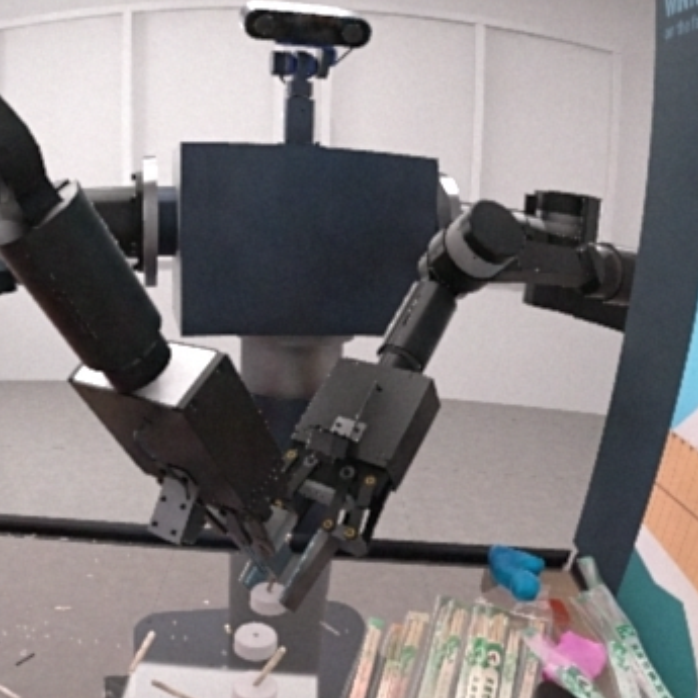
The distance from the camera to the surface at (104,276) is 28 centimeters.
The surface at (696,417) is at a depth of 46 centimeters.
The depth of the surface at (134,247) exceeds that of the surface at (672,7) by 24 centimeters.
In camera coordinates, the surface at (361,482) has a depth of 51 centimeters.
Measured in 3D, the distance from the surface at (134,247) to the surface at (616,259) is 53 centimeters.
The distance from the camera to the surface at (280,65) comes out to 78 centimeters.
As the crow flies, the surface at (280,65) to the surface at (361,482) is 54 centimeters.
